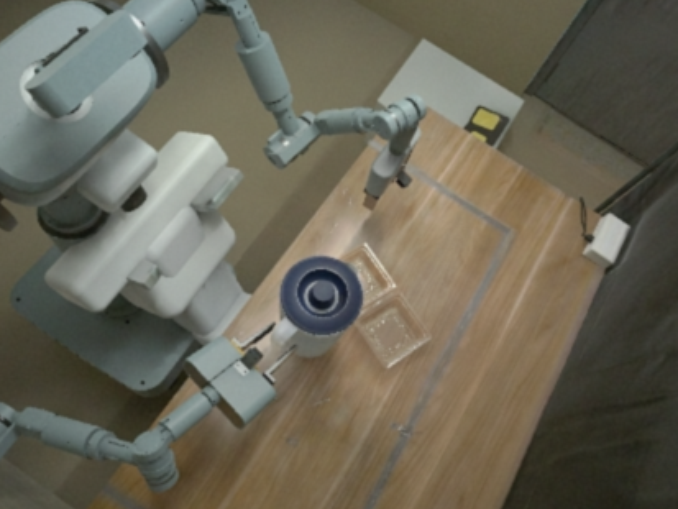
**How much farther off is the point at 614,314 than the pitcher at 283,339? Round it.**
0.2 m more distance.

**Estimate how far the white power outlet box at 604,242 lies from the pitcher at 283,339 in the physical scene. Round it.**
Estimated: 0.9 m.

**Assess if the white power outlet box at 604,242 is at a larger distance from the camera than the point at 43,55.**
yes

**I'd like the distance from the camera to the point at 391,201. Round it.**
About 1.5 m.

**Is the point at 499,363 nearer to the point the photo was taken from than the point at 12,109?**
no

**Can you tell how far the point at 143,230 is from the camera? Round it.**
1.3 m or so.

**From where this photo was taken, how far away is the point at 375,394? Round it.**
It's 1.3 m away.

